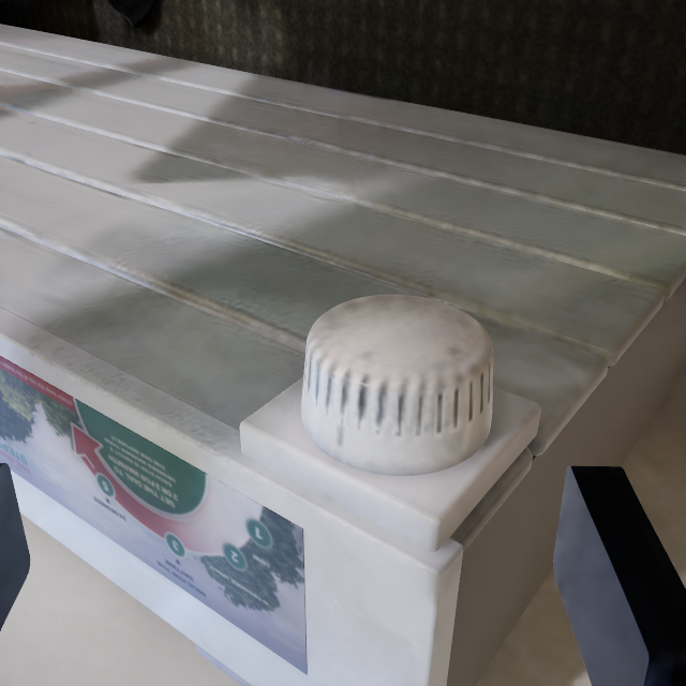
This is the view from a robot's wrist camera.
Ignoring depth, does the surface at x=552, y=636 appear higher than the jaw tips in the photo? No.
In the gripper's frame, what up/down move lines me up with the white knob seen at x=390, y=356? Move the gripper 2.8 cm down.
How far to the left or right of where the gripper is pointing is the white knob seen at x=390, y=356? 2.3 cm right, more or less.
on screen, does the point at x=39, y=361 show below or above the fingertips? The point at x=39, y=361 appears above the fingertips in the picture.
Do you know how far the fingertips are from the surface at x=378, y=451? About 10.1 cm.
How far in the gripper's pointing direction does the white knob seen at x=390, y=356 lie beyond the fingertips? Close to 9.7 cm.
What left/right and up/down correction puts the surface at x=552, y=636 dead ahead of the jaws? Adjust 10.6 cm right and 20.1 cm down.
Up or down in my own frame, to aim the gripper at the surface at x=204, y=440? In gripper coordinates, the vertical direction toward the surface at x=204, y=440 is down.
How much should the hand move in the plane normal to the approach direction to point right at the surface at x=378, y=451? The gripper should go 2.0 cm right and 5.4 cm down.
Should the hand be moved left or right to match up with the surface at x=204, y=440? Left for the surface at x=204, y=440.
